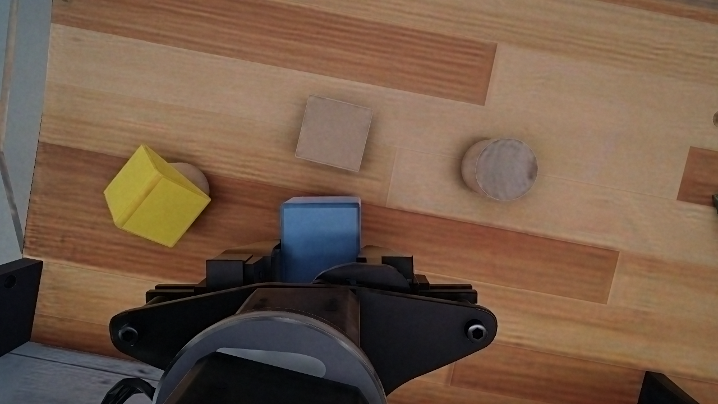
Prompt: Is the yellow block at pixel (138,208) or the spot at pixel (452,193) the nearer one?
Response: the yellow block at pixel (138,208)

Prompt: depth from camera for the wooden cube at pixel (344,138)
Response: 21.2 cm

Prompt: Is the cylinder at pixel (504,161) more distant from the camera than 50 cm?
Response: nope

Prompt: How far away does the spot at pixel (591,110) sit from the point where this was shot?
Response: 23.9 cm

